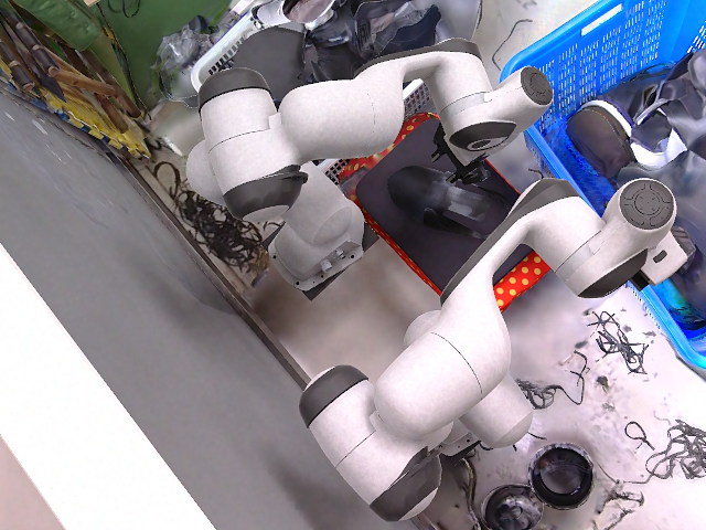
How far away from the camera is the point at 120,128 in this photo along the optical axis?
77.01 inches

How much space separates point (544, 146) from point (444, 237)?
11.75 inches

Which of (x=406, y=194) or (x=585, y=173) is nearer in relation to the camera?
(x=406, y=194)

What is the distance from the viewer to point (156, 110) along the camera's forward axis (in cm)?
216.4

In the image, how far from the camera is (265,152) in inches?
43.82

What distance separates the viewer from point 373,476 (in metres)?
1.030

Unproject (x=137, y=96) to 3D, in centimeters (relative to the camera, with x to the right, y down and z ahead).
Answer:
(-53.6, -41.8, 205.6)

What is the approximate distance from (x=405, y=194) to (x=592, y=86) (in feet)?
1.729

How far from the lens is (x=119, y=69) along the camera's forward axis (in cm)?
200.1

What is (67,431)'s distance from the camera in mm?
903

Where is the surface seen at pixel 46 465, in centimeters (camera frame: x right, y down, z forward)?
(-33.3, 21.8, 90.0)

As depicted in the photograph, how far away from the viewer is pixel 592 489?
172.4 centimetres

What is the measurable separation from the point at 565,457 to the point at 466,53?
94.8 centimetres

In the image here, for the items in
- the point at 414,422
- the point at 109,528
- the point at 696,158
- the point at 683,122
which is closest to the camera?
the point at 109,528

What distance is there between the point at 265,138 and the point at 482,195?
0.676 meters

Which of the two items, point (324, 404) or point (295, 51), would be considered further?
point (295, 51)

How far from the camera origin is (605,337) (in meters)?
1.847
